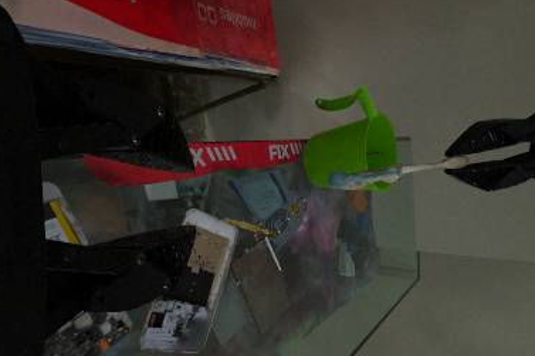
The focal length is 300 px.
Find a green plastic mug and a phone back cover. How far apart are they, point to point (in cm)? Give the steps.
Green plastic mug: pixel (329, 143), depth ≈ 45.9 cm
Phone back cover: pixel (217, 248), depth ≈ 37.4 cm
Difference across the image ≈ 21.1 cm
Depth difference = 45.9 - 37.4 = 8.5 cm
Total distance = √(difference across the image² + depth difference²) = √(21.1² + 8.5²) = 22.7 cm
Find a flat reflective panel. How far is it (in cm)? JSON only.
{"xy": [258, 265], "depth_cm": 43.1}
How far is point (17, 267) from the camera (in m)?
0.063
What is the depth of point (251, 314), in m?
0.423
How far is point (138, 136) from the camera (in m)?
0.121
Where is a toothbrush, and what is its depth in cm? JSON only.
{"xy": [361, 182], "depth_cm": 31.0}
